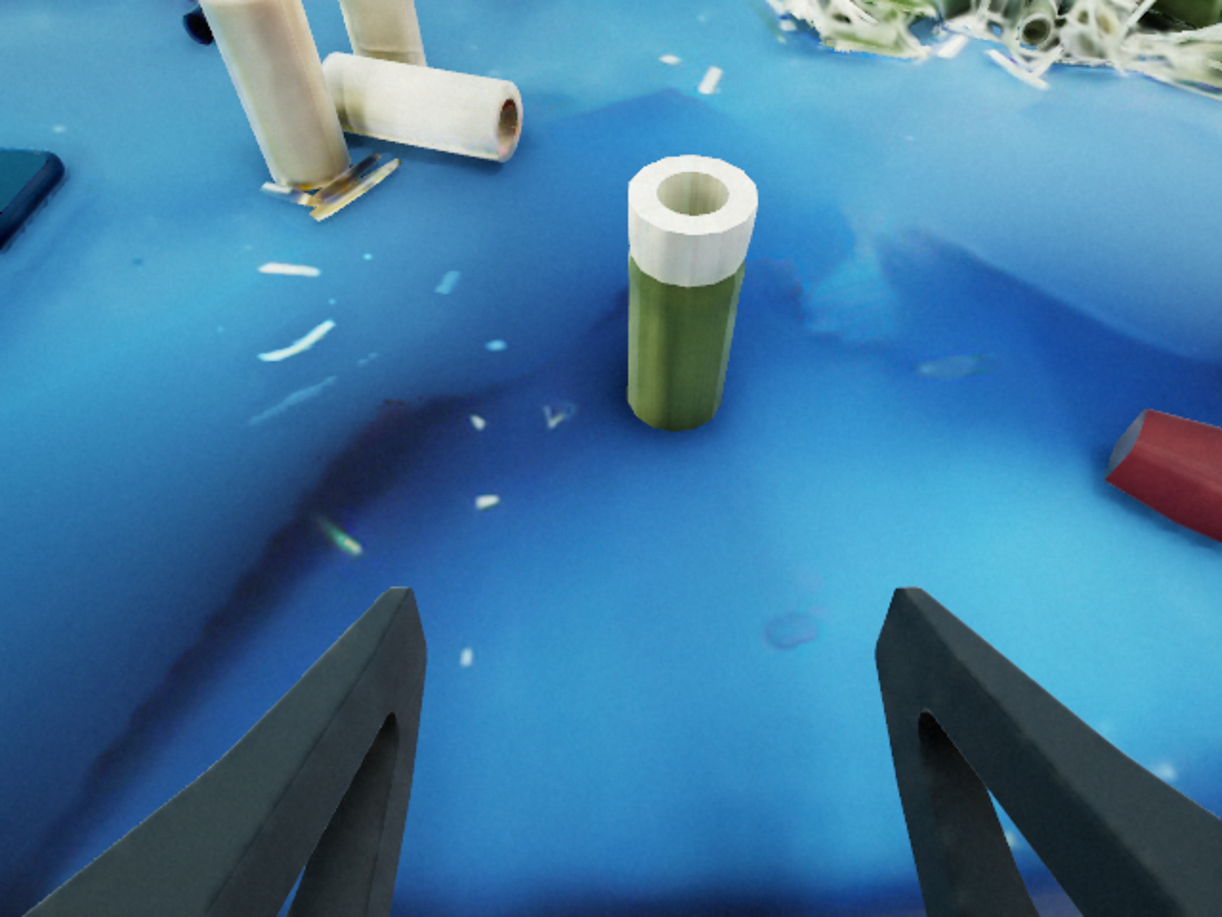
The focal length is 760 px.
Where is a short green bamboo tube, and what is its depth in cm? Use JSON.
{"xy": [673, 199], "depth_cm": 16.6}
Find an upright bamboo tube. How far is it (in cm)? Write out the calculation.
Pixel: (252, 31)
Endpoints: (240, 102), (322, 68)
Span in the image = √((322 − 240)² + (102 − 68)²) = 89 px
Physical span ≈ 2.8 cm
Depth = focal length × physical span ÷ span in the image = 760 × 2.8 ÷ 89 = 23.9 cm
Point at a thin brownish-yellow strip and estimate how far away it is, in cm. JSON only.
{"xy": [327, 203], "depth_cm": 25.5}
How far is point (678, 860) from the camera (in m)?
0.143
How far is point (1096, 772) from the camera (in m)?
0.063
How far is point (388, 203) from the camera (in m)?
0.260
